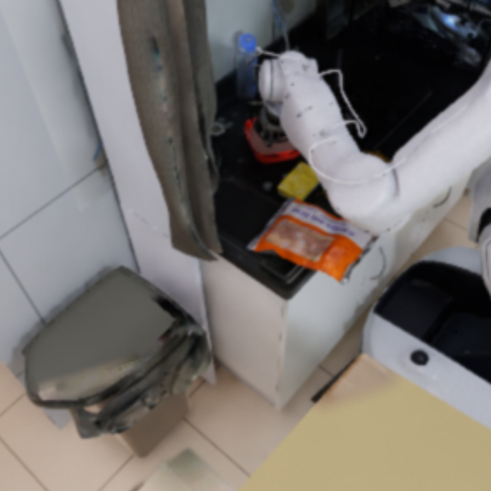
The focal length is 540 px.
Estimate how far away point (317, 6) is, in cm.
155.2
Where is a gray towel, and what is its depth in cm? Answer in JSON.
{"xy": [165, 74], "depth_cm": 79.1}
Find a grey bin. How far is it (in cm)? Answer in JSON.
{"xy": [133, 395], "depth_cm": 125.6}
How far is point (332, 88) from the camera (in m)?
1.639
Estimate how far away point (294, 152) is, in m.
1.303
